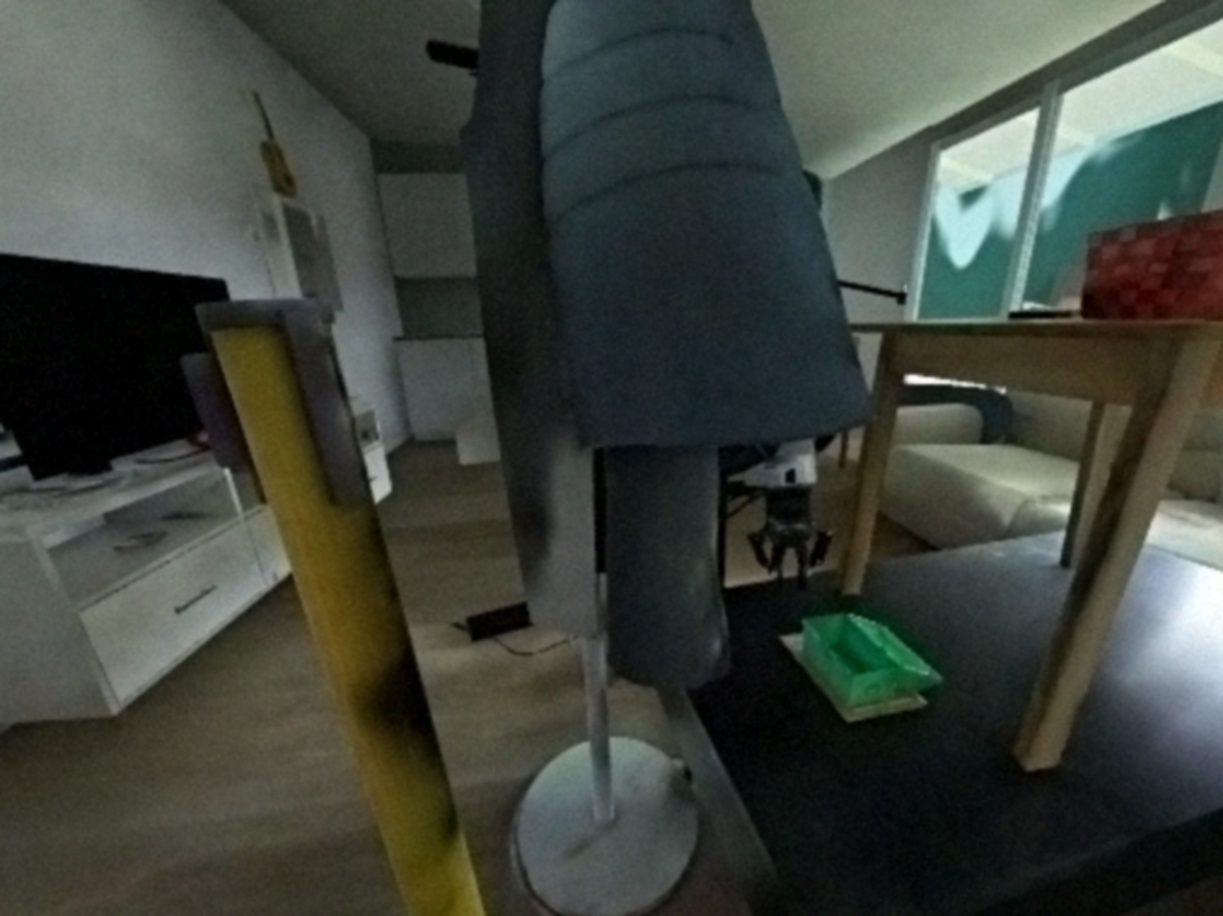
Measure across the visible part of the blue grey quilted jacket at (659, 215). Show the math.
Physical size ≈ 33.9 cm
Edge pixels: (476, 266), (804, 175)
Apparent size = √((804 - 476)² + (266 - 175)²) = 340 px
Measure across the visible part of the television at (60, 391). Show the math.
Physical size ≈ 64.4 cm
Edge pixels: (50, 478), (76, 261)
Apparent size = √((76 - 50)² + (478 - 261)²) = 219 px
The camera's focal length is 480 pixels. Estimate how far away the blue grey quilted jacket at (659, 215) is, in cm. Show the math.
Distance = focal length × physical size / apparent size = 480 × 33.9 / 340 = 47.9 cm
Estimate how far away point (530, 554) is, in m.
0.62
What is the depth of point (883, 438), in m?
0.90
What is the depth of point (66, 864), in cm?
93.5
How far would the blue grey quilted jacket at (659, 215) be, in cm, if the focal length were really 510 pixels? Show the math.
Distance = focal length × physical size / apparent size = 510 × 33.9 / 340 = 50.9 cm
